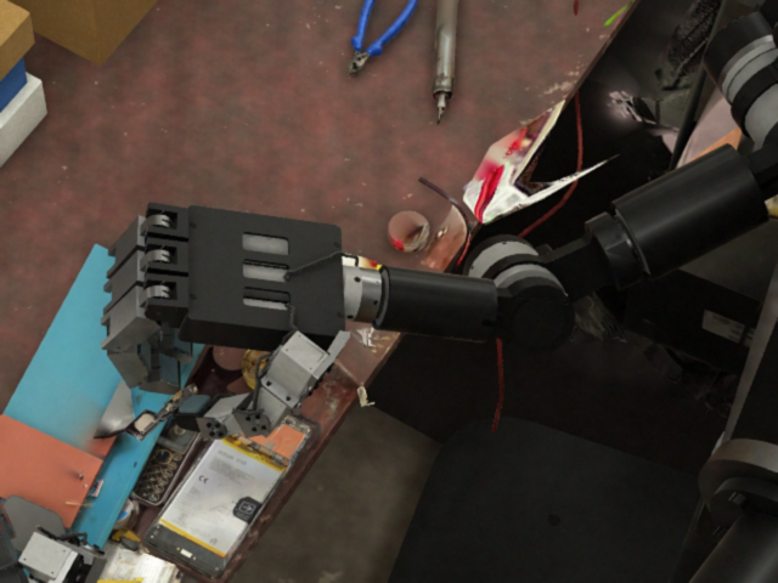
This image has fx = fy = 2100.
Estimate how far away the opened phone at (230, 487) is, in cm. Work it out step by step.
Physical size ≈ 7.5 cm
Edge pixels: (193, 462), (264, 510)
Size in pixels = √((264 − 193)² + (510 − 462)²) = 86 px
Distance = focal length × physical size / size in pixels = 2100 × 7.5 / 86 = 183.1 cm
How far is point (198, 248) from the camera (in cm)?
156.6
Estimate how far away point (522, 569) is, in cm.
211.7
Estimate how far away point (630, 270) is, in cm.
166.5
